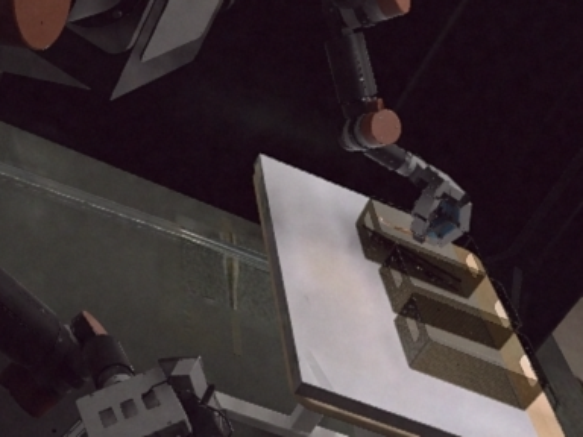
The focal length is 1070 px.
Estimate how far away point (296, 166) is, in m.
3.53
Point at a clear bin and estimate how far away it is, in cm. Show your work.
Position in the image: (482, 343)
Edge pixels: (393, 323), (549, 382)
Span in the image = sqrt((549 - 393)^2 + (382 - 323)^2) = 167 px
Actual span: about 30.2 cm
Depth = focal length * actual span / span in the image = 1070 * 30.2 / 167 = 193.5 cm
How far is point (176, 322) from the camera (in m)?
2.97
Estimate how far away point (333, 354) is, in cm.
186.0
